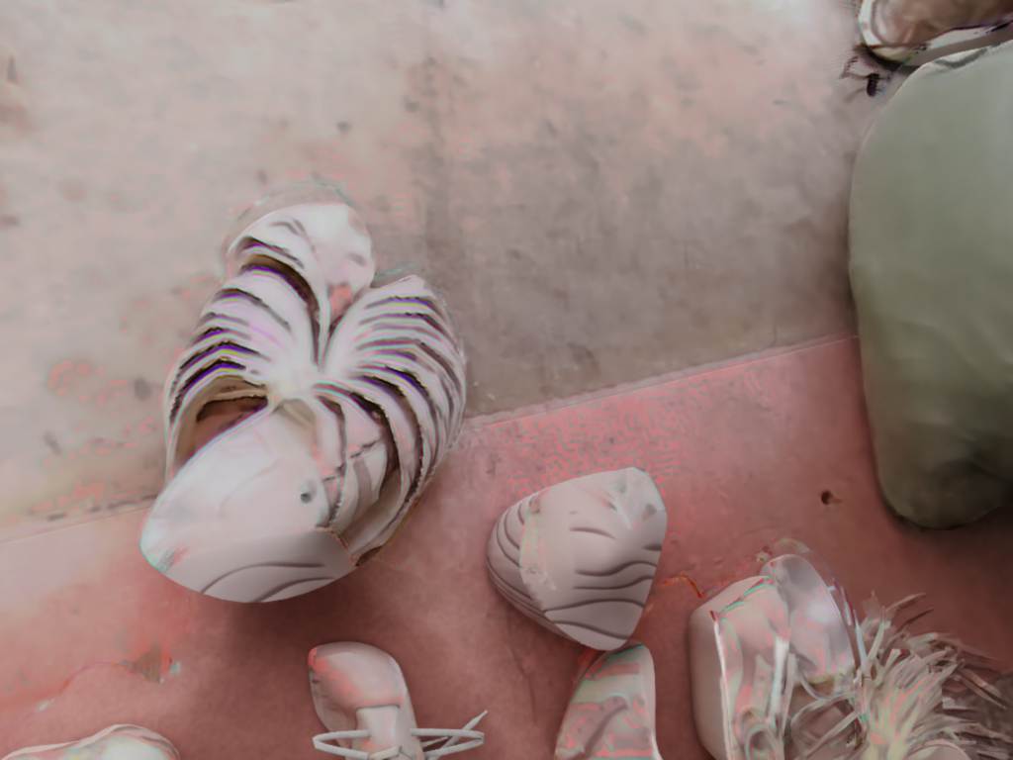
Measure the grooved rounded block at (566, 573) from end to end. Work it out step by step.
Actual size ≈ 17.4 cm
Edges: (548, 629), (600, 472)
Size in pixels = √((600 − 548)² + (629 − 472)²) = 165 px
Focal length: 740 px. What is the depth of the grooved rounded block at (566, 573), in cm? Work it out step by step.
Distance from the camera = focal length × actual size ÷ size in pixels = 740 × 17.4 ÷ 165 = 78.0 cm
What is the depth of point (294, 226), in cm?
90.0
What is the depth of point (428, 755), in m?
0.782
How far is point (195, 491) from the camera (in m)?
0.757
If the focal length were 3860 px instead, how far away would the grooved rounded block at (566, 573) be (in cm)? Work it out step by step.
Distance from the camera = focal length × actual size ÷ size in pixels = 3860 × 17.4 ÷ 165 = 407.1 cm
